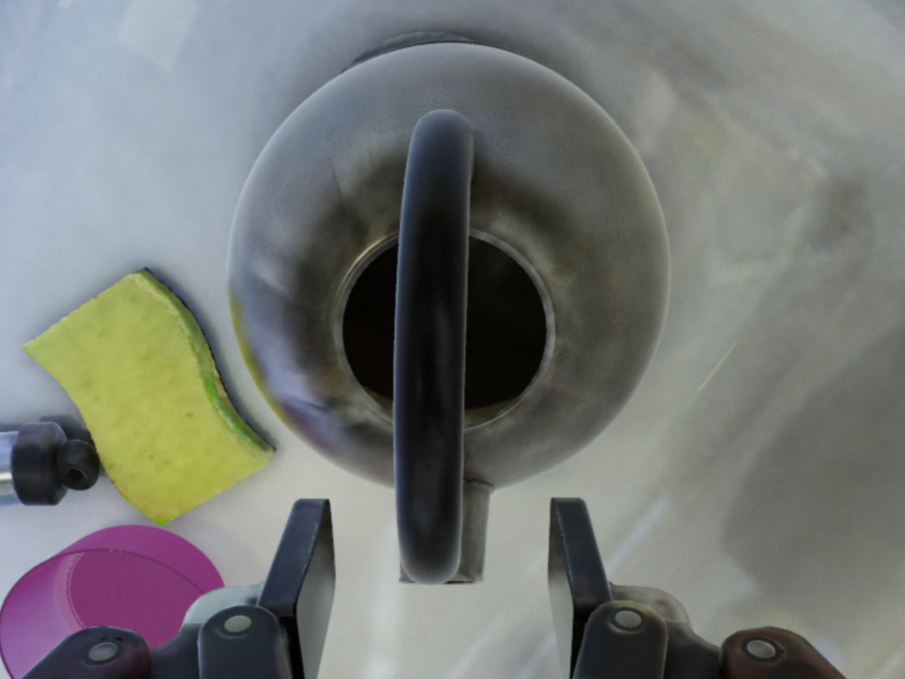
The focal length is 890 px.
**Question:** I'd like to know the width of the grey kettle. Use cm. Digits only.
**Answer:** 17.0

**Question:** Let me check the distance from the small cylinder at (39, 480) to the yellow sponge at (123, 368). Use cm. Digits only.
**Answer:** 7.1

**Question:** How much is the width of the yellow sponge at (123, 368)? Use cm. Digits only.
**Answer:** 7.3

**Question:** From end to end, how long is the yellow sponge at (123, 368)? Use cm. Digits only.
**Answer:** 11.5

